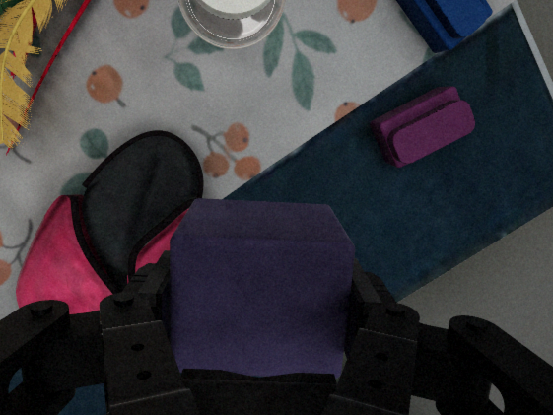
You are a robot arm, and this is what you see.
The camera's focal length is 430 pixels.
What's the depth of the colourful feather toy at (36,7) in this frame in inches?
9.8in

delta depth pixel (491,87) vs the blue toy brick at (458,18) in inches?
2.0in

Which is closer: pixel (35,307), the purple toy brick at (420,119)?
Pixel (35,307)

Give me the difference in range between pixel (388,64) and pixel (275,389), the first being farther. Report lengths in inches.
9.7in

